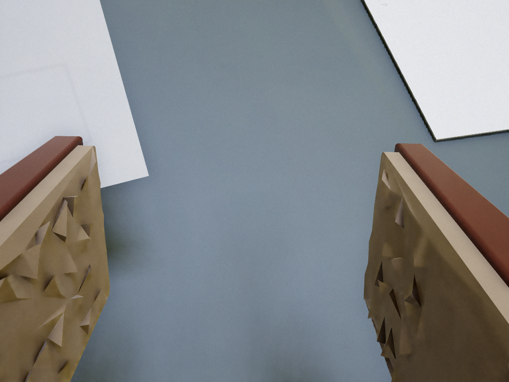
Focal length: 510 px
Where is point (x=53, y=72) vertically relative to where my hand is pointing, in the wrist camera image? 17 mm up
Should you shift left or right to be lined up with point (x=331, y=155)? right
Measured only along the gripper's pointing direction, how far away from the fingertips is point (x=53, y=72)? around 22 mm
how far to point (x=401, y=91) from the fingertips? around 114 mm
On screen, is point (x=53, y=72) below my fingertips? no
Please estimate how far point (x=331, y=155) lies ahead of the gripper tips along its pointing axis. around 78 mm
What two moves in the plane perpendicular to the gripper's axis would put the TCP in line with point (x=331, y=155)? 25 mm right; 17 mm down
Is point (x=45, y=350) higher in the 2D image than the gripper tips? no
